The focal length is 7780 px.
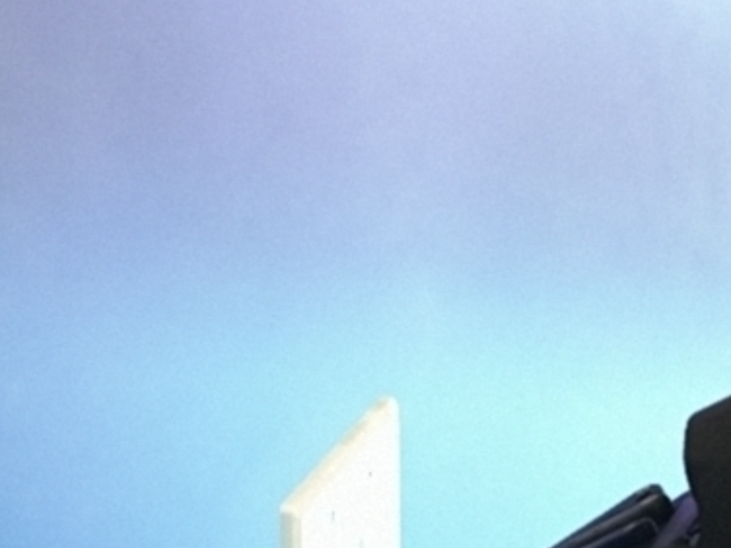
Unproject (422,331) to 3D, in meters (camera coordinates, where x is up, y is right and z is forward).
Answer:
(-0.018, 0.018, 2.478)

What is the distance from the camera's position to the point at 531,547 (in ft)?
8.696

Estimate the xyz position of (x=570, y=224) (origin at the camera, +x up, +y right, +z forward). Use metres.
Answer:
(0.017, 0.071, 2.682)

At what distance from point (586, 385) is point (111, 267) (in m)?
0.620

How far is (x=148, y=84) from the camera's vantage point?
84.47 inches

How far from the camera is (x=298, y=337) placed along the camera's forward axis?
232.3 centimetres

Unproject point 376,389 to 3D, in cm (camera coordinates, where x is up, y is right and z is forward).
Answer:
(-3.6, 0.3, 242.2)

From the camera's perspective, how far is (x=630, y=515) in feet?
7.719

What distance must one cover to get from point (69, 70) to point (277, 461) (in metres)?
0.268

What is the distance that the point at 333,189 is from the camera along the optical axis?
235.5 cm

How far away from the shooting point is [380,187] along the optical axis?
7.913 feet

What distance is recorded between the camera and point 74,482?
6.878 feet

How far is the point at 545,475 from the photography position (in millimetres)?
2665

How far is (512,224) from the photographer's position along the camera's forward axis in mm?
2594
